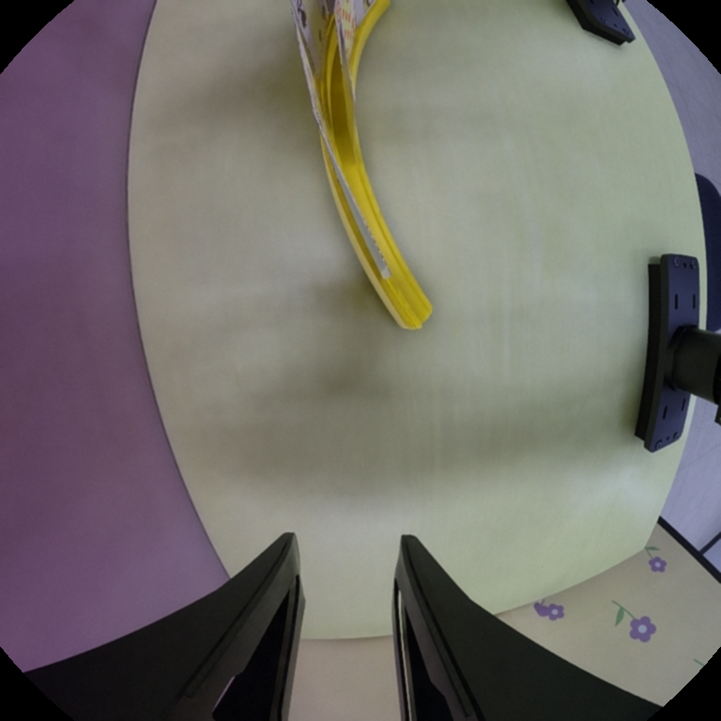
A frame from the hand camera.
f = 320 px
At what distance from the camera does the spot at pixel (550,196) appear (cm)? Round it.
Close to 19 cm.
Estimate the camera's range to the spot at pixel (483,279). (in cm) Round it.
21 cm from the camera.
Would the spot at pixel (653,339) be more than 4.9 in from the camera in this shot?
Yes.
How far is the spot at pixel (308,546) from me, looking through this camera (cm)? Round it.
It's about 26 cm away.
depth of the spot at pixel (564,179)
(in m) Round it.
I'd estimate 0.19 m.
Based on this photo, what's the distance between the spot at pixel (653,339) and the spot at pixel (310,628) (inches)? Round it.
I get 20 in.
